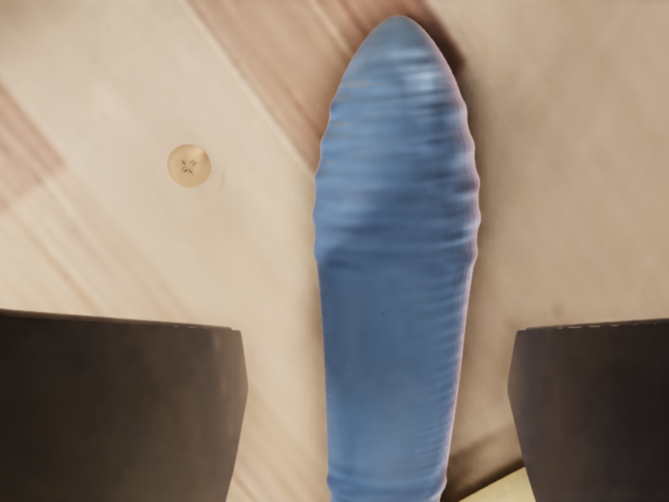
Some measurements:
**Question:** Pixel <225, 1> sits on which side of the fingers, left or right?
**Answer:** Left

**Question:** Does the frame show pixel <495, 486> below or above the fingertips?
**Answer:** Below

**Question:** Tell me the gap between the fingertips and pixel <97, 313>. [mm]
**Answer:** 52 mm

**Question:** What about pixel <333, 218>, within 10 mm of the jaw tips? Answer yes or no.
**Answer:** No

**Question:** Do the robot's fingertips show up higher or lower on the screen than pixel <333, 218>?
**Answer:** Lower

